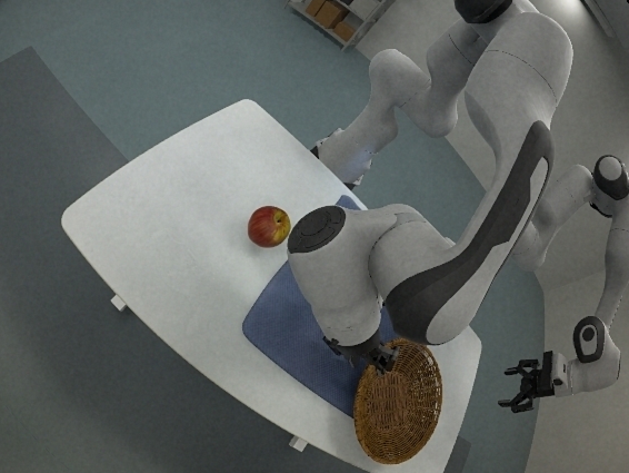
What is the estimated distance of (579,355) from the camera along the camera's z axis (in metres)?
0.382

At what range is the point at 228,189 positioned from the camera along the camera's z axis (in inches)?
20.87

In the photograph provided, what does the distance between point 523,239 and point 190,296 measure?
786 millimetres

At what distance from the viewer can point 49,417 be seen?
22.04 inches

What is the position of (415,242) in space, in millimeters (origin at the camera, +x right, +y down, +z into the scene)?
(100, 5, 264)

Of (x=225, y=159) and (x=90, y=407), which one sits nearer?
(x=225, y=159)

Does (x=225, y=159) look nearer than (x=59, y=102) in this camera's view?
Yes

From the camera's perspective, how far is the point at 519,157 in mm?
192

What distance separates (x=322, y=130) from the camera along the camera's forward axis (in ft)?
6.627

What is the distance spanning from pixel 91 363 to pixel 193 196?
3.012 ft

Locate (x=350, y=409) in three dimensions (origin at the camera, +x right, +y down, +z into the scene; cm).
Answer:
(7.6, 34.4, 48.1)

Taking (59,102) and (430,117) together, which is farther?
(59,102)

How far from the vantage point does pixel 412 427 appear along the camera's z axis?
0.517m

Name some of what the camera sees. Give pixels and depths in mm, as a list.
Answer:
- apple [266,232]: 462 mm
- basket [380,433]: 482 mm

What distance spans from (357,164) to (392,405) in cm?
62.4

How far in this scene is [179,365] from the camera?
971 millimetres

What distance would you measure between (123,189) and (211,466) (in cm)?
116.0

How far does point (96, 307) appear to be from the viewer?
0.862 meters
